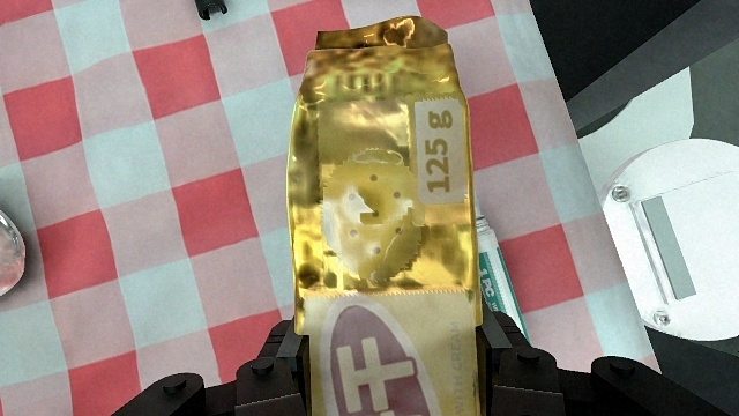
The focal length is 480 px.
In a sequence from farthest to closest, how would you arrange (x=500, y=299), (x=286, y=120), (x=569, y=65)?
(x=569, y=65) > (x=286, y=120) > (x=500, y=299)

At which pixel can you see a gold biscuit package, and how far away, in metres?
[397, 97], 0.133 metres

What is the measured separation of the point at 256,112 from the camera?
0.884 ft

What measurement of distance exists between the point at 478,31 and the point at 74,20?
233mm

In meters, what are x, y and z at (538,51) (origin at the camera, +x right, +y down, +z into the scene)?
(0.096, -0.089, 0.271)

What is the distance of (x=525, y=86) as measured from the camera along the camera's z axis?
0.27 meters

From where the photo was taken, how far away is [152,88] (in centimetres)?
27.2

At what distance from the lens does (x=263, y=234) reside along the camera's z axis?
0.27 metres

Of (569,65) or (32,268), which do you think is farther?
(569,65)

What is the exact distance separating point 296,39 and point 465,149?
0.17 m

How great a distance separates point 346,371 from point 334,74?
0.272 feet

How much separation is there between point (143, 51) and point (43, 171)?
0.293 feet

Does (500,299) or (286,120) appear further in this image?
(286,120)

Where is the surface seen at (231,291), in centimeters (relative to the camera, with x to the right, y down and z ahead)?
(-7.6, 4.6, 26.4)

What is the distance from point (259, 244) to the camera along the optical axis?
265 millimetres

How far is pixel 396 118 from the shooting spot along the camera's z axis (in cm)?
13.2

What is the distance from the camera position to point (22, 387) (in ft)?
0.87

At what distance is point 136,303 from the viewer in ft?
0.87
